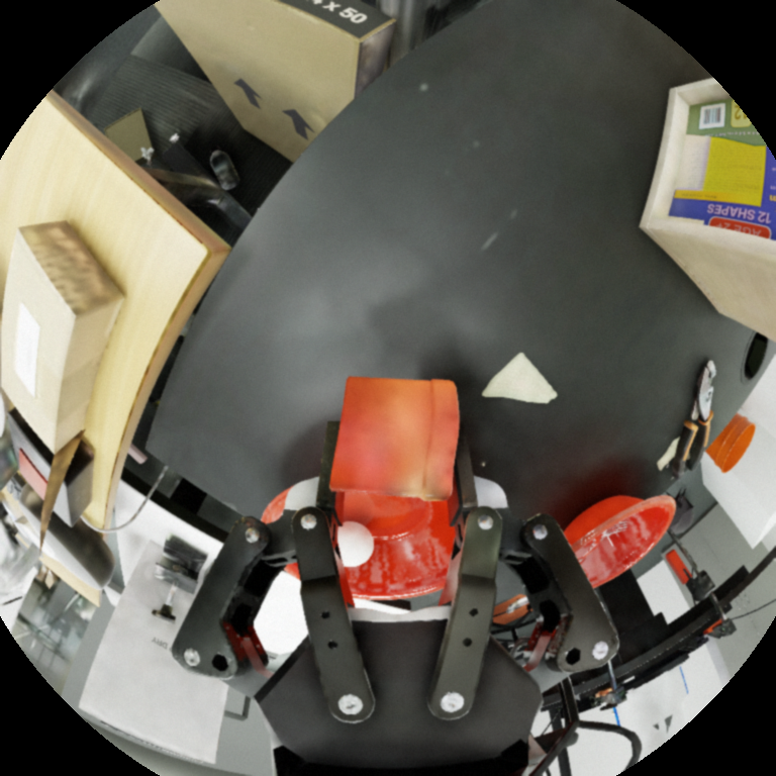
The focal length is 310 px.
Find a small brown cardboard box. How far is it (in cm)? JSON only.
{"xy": [49, 309], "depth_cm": 9.1}
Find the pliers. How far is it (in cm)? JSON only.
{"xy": [690, 432], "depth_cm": 20.8}
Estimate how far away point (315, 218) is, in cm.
14.6
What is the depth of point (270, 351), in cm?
18.2
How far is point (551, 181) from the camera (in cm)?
13.2
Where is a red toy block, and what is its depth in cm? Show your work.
Position in the image: (415, 426)
Edge pixels: (339, 430), (457, 442)
Span in the image = √((457 - 339)² + (442 - 430)²) = 119 px
True span ≈ 4.2 cm
Distance = focal length · true span / span in the image = 310 · 4.2 / 119 = 10.9 cm
